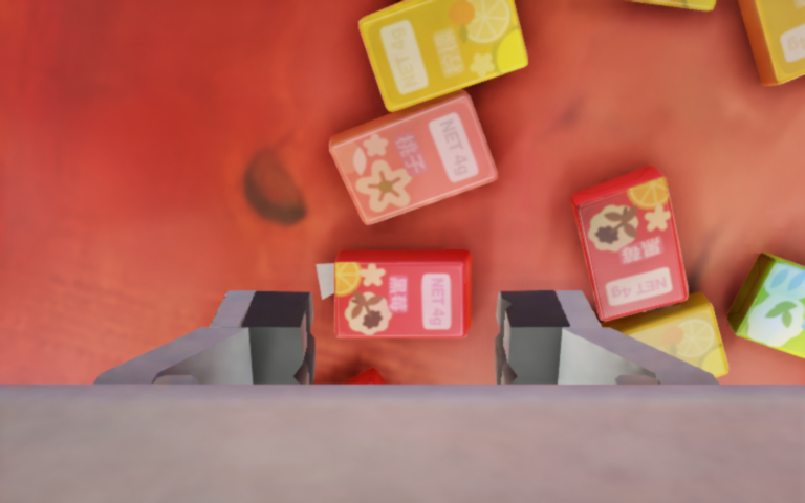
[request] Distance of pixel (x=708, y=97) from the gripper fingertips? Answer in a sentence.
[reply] I estimate 0.068m.
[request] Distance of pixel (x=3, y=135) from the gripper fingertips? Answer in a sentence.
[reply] I estimate 0.081m.
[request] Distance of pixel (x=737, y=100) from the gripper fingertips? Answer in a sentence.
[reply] I estimate 0.072m.
